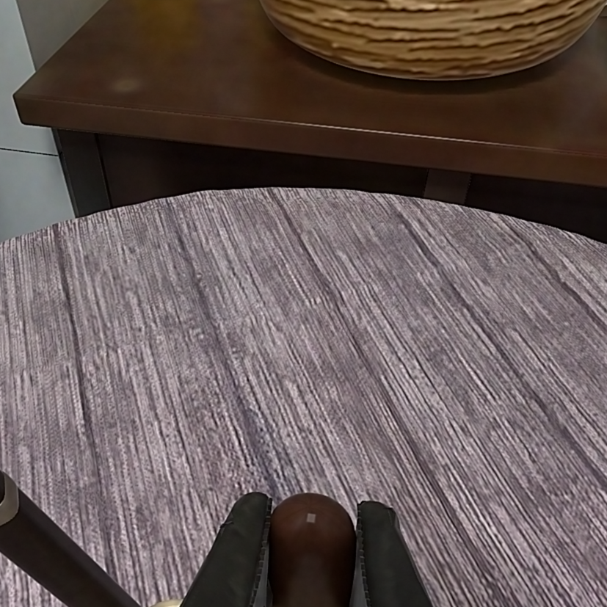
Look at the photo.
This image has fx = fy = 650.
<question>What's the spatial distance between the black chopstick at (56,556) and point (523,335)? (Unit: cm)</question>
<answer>About 37.2 cm.</answer>
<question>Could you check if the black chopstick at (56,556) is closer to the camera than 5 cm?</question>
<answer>No.</answer>
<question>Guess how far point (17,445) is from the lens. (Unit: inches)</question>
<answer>Close to 14.1 in.</answer>
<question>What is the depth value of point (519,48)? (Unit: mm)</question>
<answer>Looks like 605 mm.</answer>
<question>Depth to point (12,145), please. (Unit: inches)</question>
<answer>Looks like 31.0 in.</answer>
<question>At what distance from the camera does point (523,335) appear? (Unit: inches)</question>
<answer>About 17.0 in.</answer>
